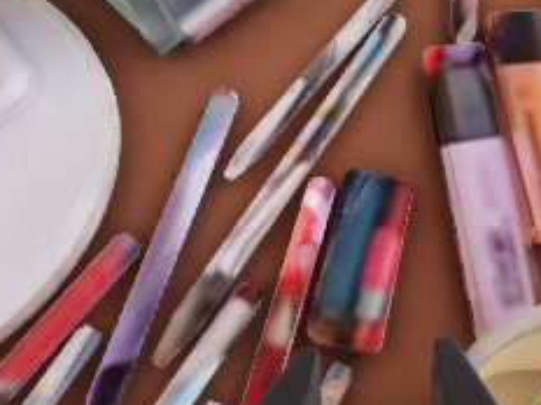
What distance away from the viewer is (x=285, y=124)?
268mm

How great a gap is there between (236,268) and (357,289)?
1.70 inches

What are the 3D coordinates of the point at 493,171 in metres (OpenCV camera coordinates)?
(0.079, -0.011, 0.240)

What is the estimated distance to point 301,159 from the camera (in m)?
0.255

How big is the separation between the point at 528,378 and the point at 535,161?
7.5cm

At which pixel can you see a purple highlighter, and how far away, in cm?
(460, 73), 25.8 cm

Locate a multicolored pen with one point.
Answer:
(332, 110)

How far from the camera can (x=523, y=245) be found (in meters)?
0.228

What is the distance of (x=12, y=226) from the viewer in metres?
0.247

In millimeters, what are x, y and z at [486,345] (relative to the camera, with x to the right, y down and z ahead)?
(47, 32, 150)

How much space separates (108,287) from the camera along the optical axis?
0.831ft

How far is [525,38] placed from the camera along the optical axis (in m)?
0.260

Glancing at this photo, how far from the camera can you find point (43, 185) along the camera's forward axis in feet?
0.826

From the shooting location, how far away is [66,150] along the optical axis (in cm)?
25.7

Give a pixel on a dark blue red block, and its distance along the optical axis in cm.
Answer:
(367, 289), 23.1 cm

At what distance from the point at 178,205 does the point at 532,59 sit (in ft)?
0.471
